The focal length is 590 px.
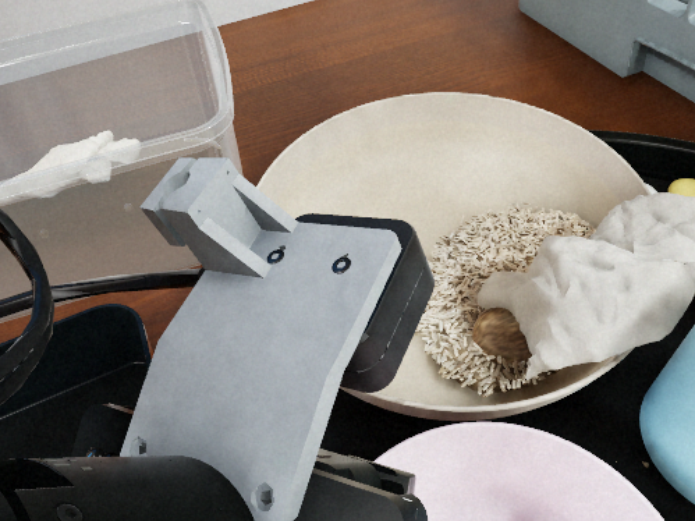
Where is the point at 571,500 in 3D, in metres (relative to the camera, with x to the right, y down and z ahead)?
(0.084, 0.090, 0.218)

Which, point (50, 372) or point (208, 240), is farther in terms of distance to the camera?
point (50, 372)

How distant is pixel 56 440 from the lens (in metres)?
0.298

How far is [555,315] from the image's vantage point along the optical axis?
238 mm

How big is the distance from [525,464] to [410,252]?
11.9 cm

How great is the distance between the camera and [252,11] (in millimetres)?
625

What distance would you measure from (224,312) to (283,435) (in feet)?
0.123

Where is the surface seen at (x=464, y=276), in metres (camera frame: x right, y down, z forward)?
(0.062, 0.008, 0.308)

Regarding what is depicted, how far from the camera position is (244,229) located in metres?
0.158

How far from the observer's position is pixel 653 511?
18.7cm

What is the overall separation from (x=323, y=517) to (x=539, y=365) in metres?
0.145

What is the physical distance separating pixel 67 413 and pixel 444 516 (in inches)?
7.91

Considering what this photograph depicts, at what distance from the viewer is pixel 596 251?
0.244m

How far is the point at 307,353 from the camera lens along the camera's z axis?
13.1cm

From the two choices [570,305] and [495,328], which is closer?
[570,305]

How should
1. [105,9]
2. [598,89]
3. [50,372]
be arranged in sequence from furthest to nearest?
1. [105,9]
2. [598,89]
3. [50,372]

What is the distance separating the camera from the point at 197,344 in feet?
0.477
